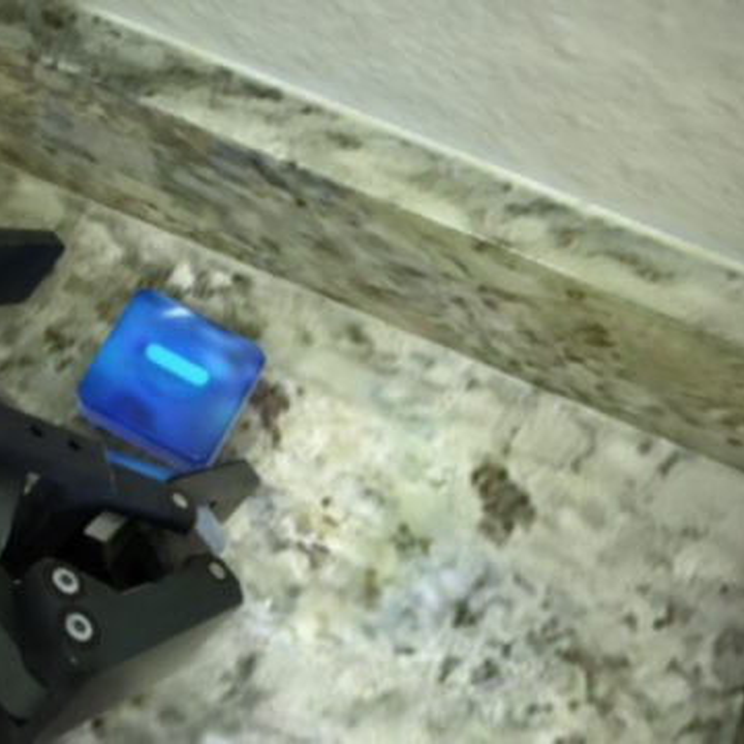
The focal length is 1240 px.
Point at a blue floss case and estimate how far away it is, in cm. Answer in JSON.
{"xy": [197, 389], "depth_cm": 33.9}
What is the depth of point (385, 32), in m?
0.266
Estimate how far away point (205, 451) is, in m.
0.333
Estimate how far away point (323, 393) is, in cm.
35.9
